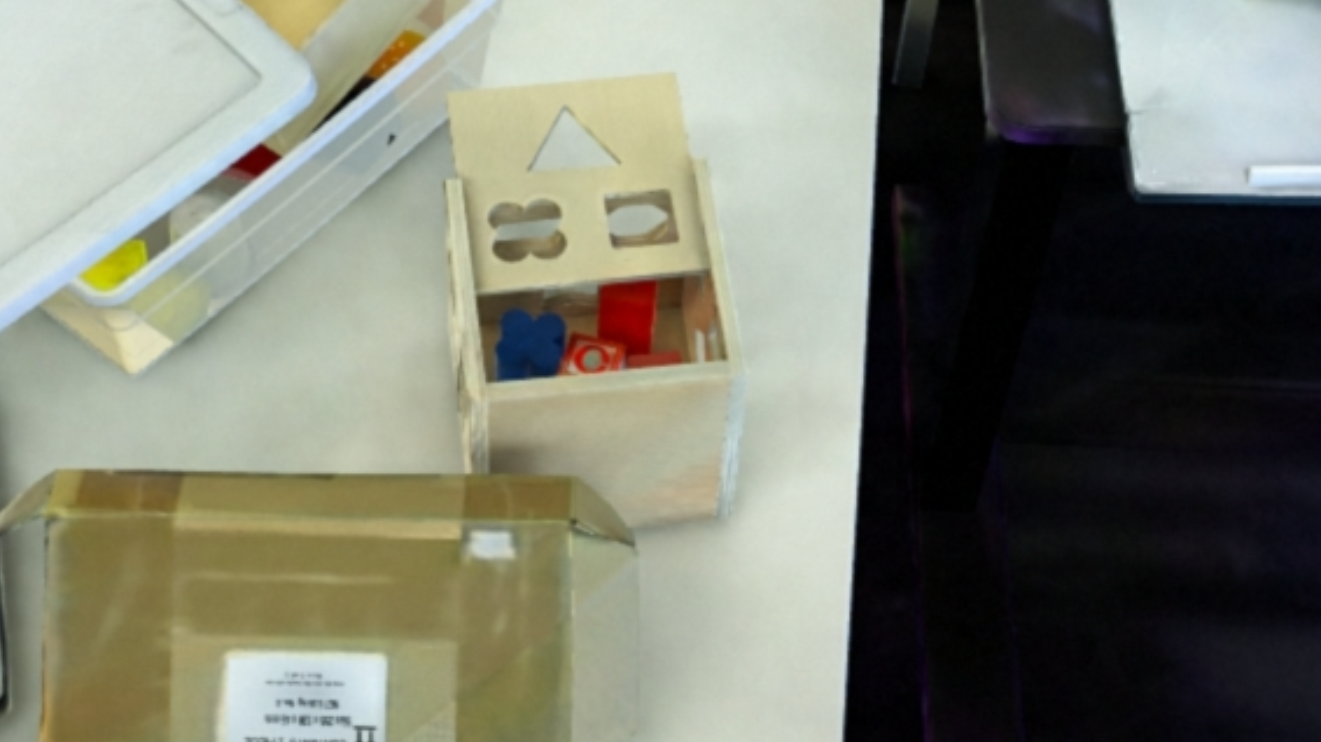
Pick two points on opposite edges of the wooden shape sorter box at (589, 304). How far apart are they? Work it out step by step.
Actual size ≈ 14.8 cm
Edges: (448, 317), (732, 292)
Size in pixels = sqrt((732 - 448)^2 + (317 - 292)^2) = 285 px
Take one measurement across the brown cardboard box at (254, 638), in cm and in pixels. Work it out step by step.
Actual size ≈ 28.5 cm
Edges: (42, 637), (639, 641)
Size in pixels = sqrt((639 - 42)^2 + (641 - 637)^2) = 597 px
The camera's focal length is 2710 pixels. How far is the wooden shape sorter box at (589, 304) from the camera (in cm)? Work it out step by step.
Depth = focal length * actual size / size in pixels = 2710 * 14.8 / 285 = 140.7 cm
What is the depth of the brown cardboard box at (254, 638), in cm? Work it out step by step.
Depth = focal length * actual size / size in pixels = 2710 * 28.5 / 597 = 129.4 cm
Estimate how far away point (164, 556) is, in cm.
129.8
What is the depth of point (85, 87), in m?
1.45
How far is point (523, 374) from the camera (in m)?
1.46
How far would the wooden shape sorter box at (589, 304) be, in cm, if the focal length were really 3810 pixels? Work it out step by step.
Depth = focal length * actual size / size in pixels = 3810 * 14.8 / 285 = 197.9 cm
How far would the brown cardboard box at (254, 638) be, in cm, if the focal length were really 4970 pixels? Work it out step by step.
Depth = focal length * actual size / size in pixels = 4970 * 28.5 / 597 = 237.3 cm
